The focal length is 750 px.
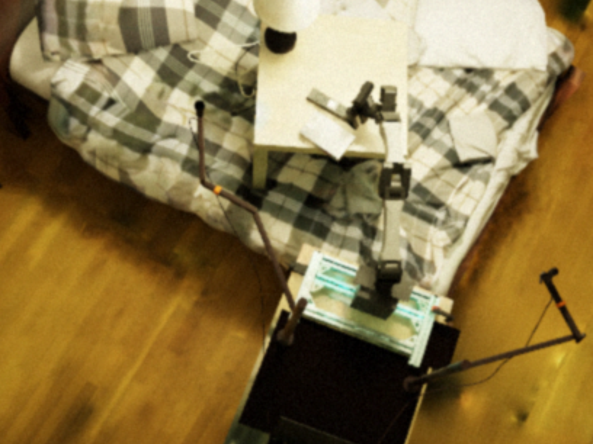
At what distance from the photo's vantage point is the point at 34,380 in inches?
133.26

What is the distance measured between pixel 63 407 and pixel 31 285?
0.58 m

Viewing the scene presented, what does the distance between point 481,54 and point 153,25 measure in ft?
4.57

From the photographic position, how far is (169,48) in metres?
3.22

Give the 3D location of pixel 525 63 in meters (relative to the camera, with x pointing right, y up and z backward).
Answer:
(1.002, 0.696, -3.250)

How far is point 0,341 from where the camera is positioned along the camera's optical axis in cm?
342.3

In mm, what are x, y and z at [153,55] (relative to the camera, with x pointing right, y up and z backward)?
(-593, 691, -3201)

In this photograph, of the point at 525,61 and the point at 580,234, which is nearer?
the point at 525,61

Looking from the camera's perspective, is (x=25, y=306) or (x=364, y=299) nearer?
(x=364, y=299)

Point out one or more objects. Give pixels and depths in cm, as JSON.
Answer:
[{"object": "plaid pillow", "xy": [112, 12], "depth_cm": 305.1}, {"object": "thick paperback book", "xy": [329, 145], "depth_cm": 264.5}, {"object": "white pillow", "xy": [477, 39], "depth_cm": 325.5}]

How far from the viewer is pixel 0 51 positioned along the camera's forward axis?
3.14 meters

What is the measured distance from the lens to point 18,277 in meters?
3.51

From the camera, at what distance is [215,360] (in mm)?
3477

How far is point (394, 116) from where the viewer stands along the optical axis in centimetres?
246.9

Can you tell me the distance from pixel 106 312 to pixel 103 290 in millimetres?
104

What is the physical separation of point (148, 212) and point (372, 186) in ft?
3.90

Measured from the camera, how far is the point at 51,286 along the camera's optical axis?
138.36 inches

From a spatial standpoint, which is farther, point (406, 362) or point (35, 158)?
point (35, 158)
